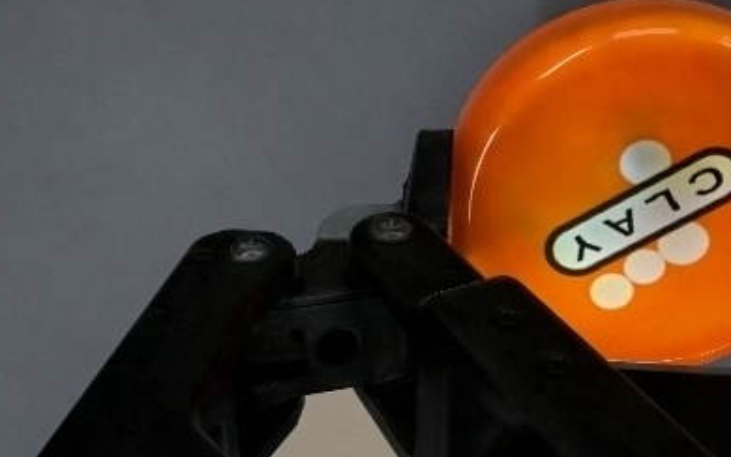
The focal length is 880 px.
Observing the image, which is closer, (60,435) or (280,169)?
(60,435)

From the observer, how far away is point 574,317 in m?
0.161

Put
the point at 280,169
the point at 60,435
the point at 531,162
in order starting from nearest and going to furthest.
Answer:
the point at 60,435, the point at 531,162, the point at 280,169

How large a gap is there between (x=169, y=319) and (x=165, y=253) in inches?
4.82

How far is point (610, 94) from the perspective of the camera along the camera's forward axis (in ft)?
0.456

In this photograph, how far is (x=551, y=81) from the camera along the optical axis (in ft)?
0.458

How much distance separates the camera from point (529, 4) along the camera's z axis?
18.2 cm

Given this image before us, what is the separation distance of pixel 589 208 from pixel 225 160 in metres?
0.093

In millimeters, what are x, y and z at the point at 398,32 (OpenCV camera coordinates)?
(7, -42, 189)

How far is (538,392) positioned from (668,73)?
2.89 inches

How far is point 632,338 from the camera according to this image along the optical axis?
16.2 centimetres

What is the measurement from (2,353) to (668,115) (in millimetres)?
184

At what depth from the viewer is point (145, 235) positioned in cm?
22.1

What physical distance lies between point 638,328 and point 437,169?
0.051 meters

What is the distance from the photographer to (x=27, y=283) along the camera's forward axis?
9.10 inches

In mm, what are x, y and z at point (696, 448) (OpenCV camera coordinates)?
(29, 19, 76)

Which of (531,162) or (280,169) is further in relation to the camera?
(280,169)

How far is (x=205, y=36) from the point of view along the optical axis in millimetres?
194

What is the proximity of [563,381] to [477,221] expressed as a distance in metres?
0.071

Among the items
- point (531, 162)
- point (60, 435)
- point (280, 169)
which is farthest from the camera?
point (280, 169)

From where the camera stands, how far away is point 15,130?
0.209 meters

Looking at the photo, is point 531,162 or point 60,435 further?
point 531,162

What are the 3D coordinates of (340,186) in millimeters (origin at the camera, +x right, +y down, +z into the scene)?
(-6, -10, 209)
